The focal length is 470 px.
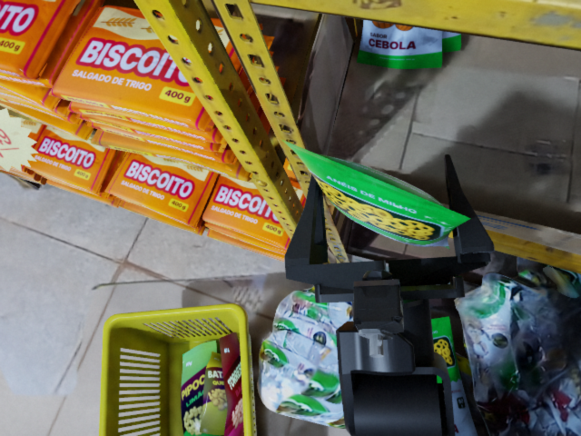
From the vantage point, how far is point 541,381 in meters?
0.732

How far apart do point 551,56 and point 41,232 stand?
128.6 cm

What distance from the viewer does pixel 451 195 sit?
0.325m

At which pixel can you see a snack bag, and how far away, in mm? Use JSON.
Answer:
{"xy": [396, 203], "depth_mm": 280}

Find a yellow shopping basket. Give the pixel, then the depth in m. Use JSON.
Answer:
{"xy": [131, 335], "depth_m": 1.012}

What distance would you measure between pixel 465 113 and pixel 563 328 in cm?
36.8

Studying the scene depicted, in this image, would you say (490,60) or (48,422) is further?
(48,422)

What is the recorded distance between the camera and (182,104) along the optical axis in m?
0.489

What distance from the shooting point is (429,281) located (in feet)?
1.219

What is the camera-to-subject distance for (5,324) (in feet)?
4.098

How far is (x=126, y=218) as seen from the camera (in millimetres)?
1274

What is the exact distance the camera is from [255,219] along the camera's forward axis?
0.888 meters

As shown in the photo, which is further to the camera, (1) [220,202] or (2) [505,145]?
(1) [220,202]

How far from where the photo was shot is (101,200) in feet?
3.416

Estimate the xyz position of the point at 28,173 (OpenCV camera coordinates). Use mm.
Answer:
(-593, -102, 1057)

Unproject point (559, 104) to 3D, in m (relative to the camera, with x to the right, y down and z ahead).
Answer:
(0.334, -0.141, 0.579)

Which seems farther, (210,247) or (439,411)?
(210,247)

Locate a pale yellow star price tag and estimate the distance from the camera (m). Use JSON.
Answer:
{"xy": [10, 145], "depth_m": 0.738}

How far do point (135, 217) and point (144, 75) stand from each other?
0.820 metres

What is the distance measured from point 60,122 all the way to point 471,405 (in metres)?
0.796
